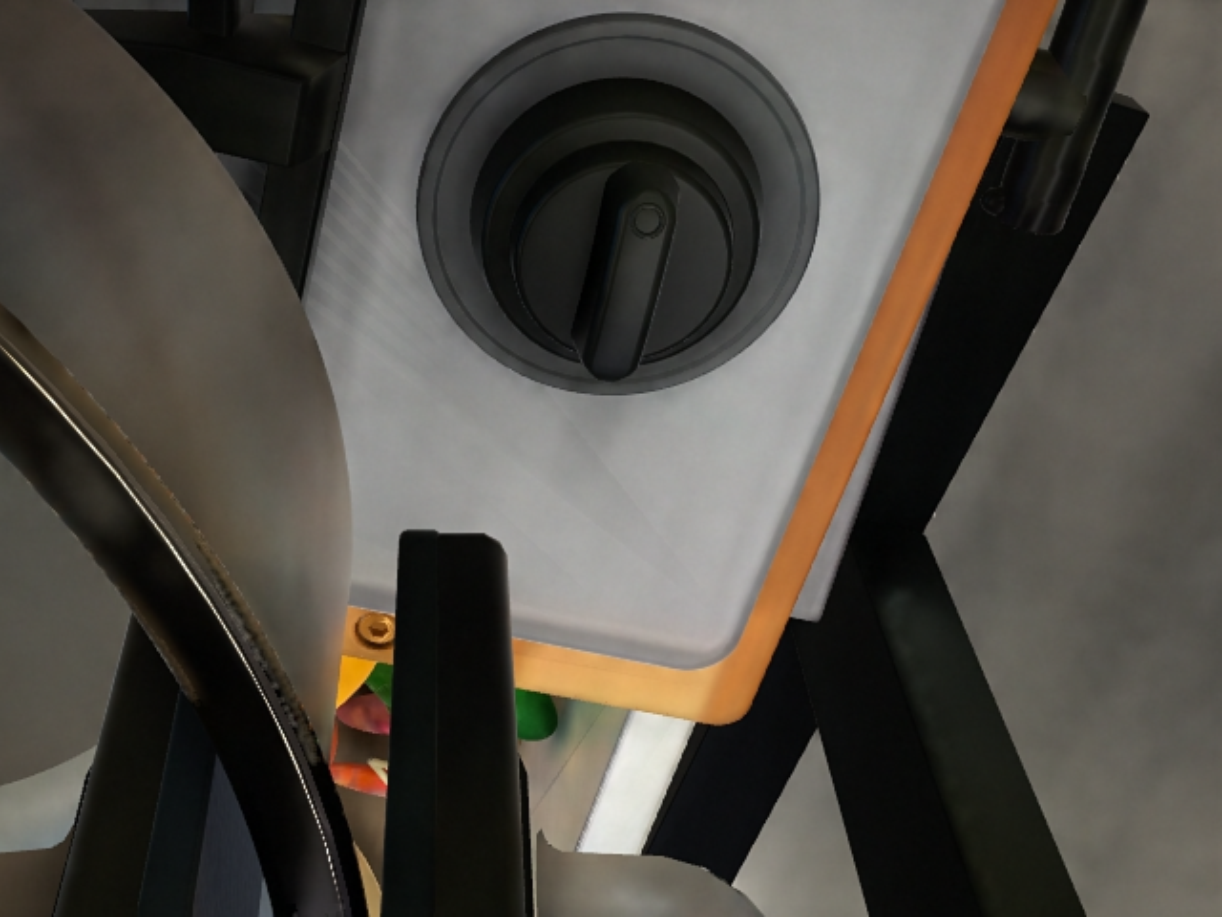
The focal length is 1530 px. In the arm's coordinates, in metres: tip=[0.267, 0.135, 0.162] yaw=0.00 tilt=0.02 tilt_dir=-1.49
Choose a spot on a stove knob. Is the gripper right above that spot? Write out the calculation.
Stove knob: at (606, 182)
Spot straight below the gripper: (408, 165)
Gap right in the picture ≈ 0.023 m
Gap up in the picture ≈ 0.004 m
Picture right, in the arm's axes = (cos(yaw), sin(yaw)) = (cos(0.00), sin(0.00)) = (1.000, 0.000)
Picture up, in the arm's axes = (-sin(yaw), cos(yaw)) = (0.000, 1.000)
Move = gap right * picture right + gap up * picture up = 0.023 * (1.000, 0.000) + 0.004 * (0.000, 1.000) = (0.023, 0.004) m
New position = tip + move = (0.267, 0.135) + (0.023, 0.004) = (0.290, 0.139) m
Distance to move = sqrt(0.023^2 + 0.004^2) = 0.023 m
Lined up (within 0.02 m)? 0.023 >= 0.02, so no
